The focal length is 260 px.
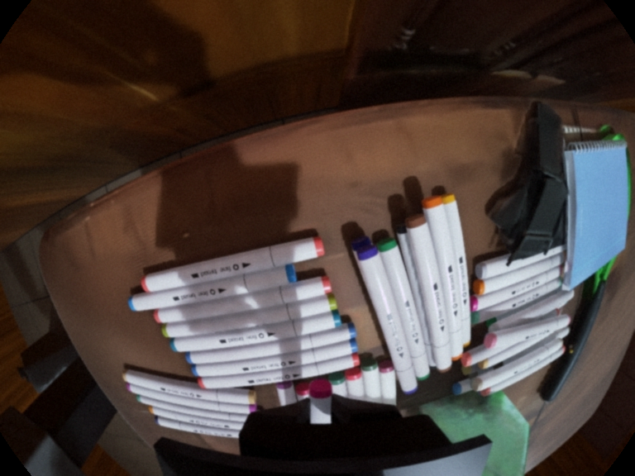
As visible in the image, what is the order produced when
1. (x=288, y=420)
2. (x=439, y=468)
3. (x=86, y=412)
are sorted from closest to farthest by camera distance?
(x=439, y=468) < (x=288, y=420) < (x=86, y=412)

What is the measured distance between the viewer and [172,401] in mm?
197

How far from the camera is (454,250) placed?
18.5cm

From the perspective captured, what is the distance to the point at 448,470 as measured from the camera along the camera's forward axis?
0.046m

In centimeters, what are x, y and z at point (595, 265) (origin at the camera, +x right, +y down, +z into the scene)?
(36.1, 3.6, 18.9)

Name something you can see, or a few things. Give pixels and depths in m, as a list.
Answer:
- blue spiral notebook (603, 195): 0.170 m

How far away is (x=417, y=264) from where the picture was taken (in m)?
0.174

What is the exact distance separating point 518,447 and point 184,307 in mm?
345

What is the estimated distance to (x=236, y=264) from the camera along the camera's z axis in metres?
0.174

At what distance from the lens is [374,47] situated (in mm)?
363

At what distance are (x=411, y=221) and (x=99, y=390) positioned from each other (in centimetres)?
65.8

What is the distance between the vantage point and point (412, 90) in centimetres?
62.9

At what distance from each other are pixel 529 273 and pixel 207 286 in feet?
0.982

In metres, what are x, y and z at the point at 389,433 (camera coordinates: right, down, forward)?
(0.024, 0.066, 0.067)

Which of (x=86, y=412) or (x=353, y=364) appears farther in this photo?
(x=86, y=412)

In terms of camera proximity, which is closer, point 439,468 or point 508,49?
point 439,468

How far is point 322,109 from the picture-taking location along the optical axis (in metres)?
0.834

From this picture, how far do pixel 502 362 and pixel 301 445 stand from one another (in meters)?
0.260
